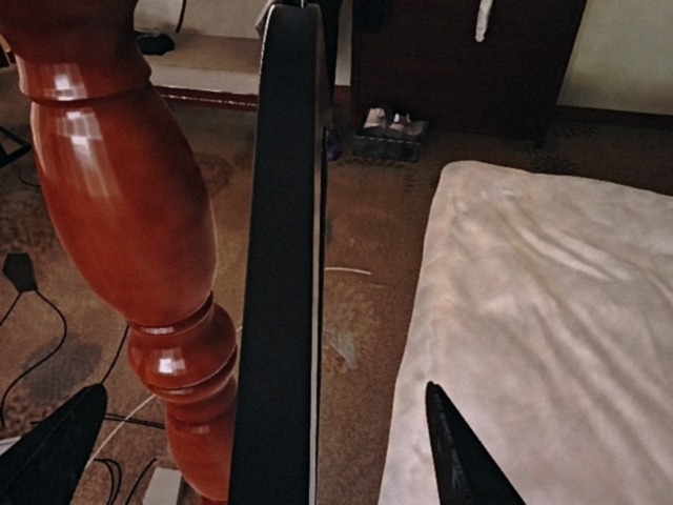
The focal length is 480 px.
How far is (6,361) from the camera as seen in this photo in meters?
1.607

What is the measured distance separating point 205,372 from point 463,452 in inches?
9.87

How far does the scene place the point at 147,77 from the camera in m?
0.199

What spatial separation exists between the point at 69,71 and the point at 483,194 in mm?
1227

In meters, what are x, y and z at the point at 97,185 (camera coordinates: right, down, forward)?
(-0.099, -0.028, 0.198)

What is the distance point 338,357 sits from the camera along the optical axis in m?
1.628

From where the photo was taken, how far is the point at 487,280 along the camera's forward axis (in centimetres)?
104.4

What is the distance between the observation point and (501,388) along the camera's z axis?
32.42 inches

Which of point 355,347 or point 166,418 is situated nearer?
point 166,418

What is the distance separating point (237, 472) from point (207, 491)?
358mm

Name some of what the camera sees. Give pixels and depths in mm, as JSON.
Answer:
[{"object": "reddish-brown wooden clothes stand", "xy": [87, 56], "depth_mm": 176}, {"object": "black clothes hanger", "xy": [298, 95], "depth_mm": 111}]

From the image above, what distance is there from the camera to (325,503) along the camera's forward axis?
1.255m

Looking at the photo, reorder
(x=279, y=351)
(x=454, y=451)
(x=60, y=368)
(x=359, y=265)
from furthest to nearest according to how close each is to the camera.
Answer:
1. (x=359, y=265)
2. (x=60, y=368)
3. (x=279, y=351)
4. (x=454, y=451)

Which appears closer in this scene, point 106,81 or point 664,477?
point 106,81

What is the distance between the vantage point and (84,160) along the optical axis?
192 millimetres

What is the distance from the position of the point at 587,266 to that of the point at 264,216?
115.2 cm

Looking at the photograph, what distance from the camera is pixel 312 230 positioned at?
9.9 centimetres

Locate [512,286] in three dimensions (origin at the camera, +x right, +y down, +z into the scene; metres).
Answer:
(0.377, 0.073, 1.022)
